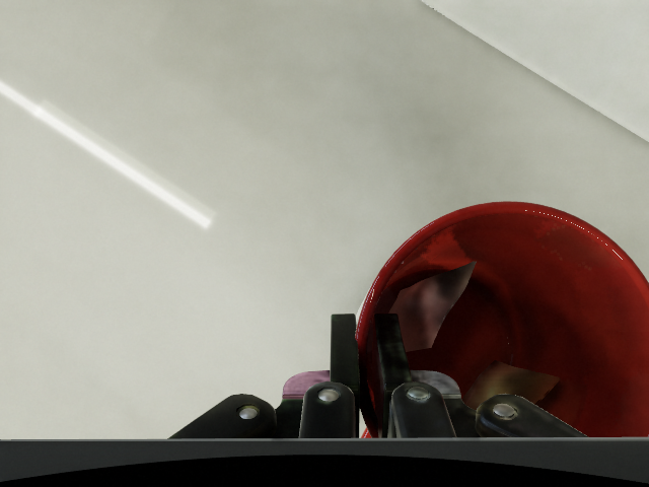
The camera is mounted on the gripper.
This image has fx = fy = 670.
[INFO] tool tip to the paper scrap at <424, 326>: 45 mm
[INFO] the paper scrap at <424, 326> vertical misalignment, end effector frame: down: 15 mm
